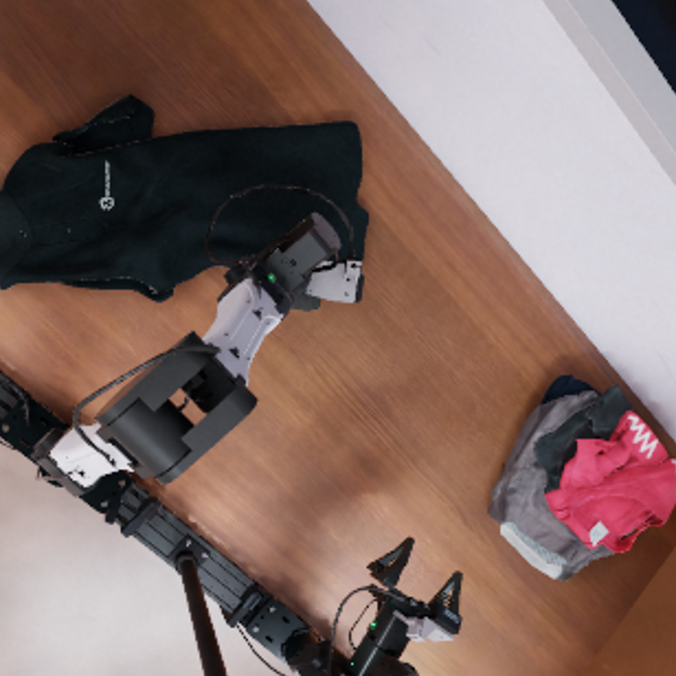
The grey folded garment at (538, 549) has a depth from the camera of 118.2 centimeters.
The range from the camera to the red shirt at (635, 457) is 116.3 centimeters.
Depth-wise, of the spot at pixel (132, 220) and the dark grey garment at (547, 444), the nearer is the spot at pixel (132, 220).
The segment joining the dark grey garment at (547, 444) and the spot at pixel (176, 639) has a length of 119.5 centimeters.
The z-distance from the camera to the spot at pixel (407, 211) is 111.3 centimeters.
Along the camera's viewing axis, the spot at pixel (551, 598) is 125.2 centimeters out.
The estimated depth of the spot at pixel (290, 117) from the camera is 103.3 centimeters.
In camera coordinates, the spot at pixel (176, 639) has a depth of 170.9 centimeters.
